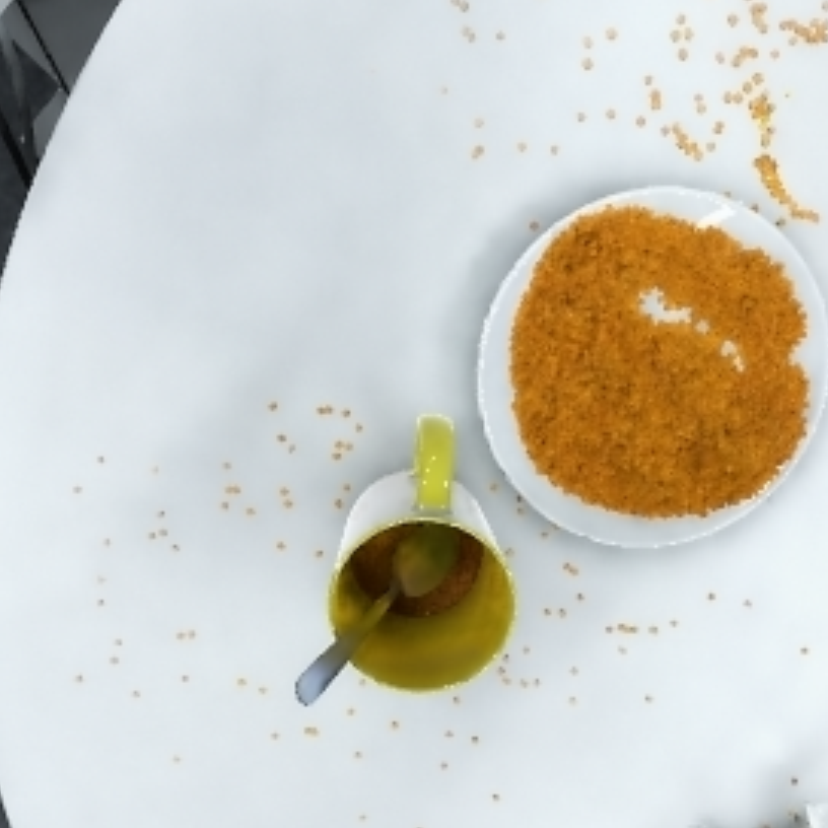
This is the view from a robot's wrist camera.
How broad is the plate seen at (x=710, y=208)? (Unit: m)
0.190 meters
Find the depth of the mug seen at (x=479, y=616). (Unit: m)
0.347 meters
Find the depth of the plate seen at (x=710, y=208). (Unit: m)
0.351 meters
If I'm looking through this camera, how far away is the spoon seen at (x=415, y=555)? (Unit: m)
0.368 meters
